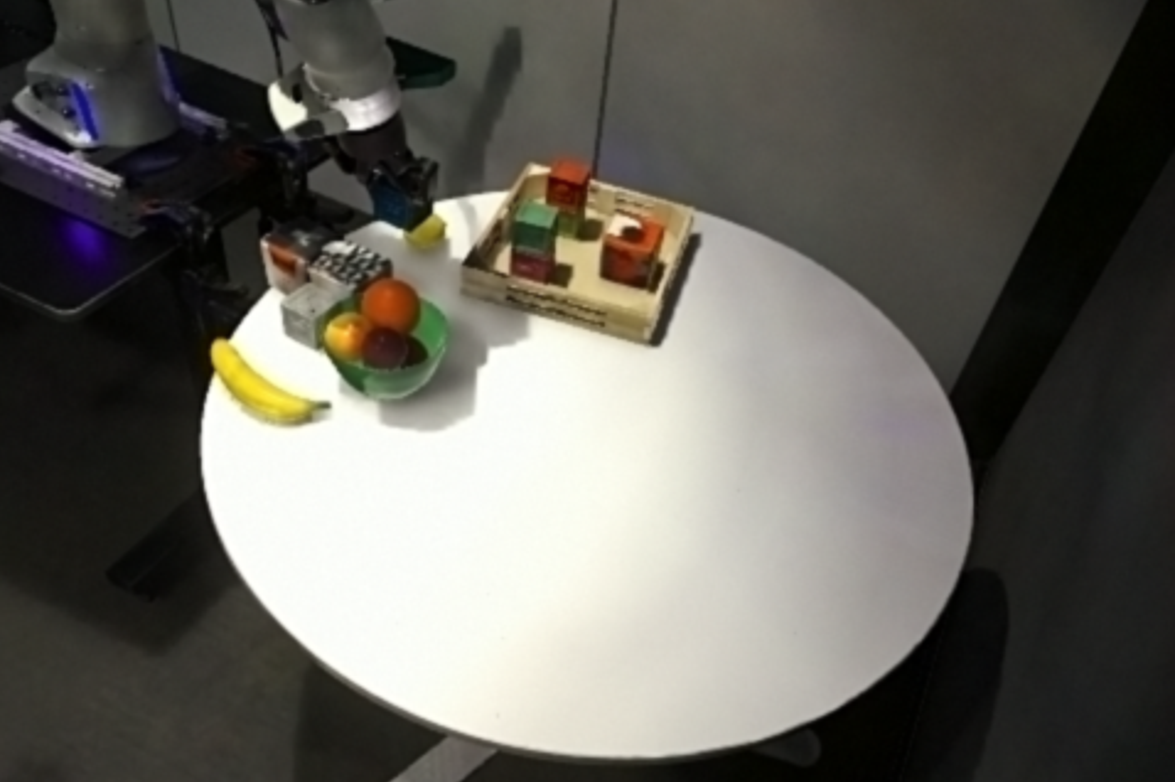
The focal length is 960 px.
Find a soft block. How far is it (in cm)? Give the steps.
Location: (347, 266)
Endpoints: (319, 285), (378, 253)
Size in the image = √((378 − 319)² + (285 − 253)²) = 67 px
True size ≈ 8.6 cm
Depth = focal length × true size ÷ size in the image = 960 × 8.6 ÷ 67 = 123.2 cm
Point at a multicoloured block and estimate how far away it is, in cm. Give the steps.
Location: (640, 249)
Endpoints: (621, 284), (638, 216)
Size in the image = √((638 − 621)² + (284 − 216)²) = 70 px
True size ≈ 10.5 cm
Depth = focal length × true size ÷ size in the image = 960 × 10.5 ÷ 70 = 144.0 cm
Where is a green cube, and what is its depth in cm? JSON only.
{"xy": [539, 242], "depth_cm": 137.5}
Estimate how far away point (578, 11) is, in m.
2.058
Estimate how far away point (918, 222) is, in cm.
206.1
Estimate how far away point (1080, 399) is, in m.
1.647
